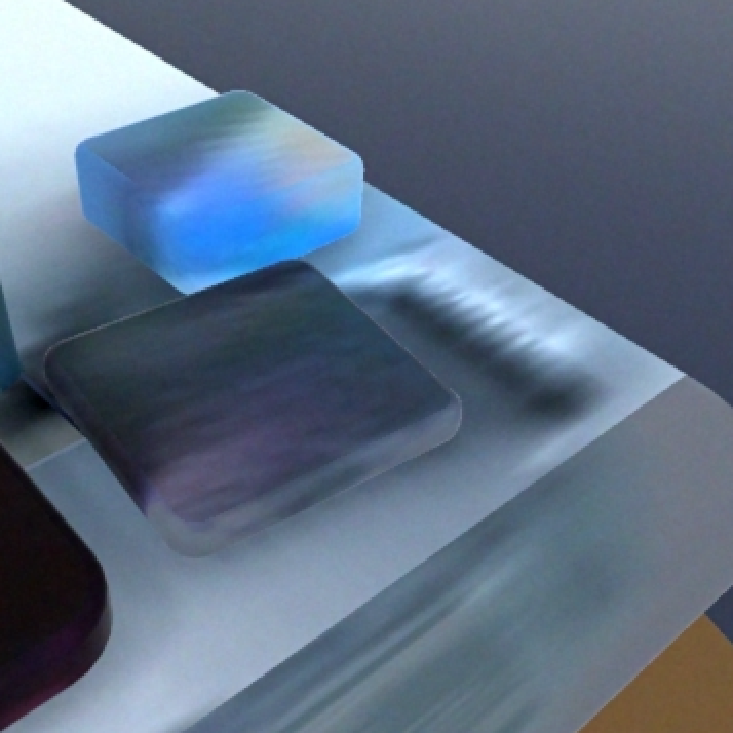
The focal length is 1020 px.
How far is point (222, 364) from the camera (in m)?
0.256
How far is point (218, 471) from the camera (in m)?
0.230
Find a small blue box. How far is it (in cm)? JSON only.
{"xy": [237, 161], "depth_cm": 29.9}
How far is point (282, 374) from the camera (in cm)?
25.5
